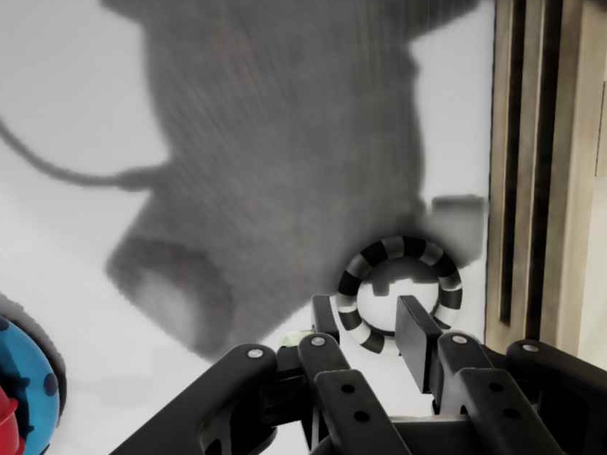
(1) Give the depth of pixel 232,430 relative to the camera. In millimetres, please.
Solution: 114 millimetres
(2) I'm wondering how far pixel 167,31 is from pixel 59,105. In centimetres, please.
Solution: 5.5 centimetres
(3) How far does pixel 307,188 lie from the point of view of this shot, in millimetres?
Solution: 187 millimetres
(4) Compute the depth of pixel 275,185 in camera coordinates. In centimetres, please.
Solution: 18.6 centimetres
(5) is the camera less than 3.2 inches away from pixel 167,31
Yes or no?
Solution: No
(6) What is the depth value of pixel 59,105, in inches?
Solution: 6.8 inches
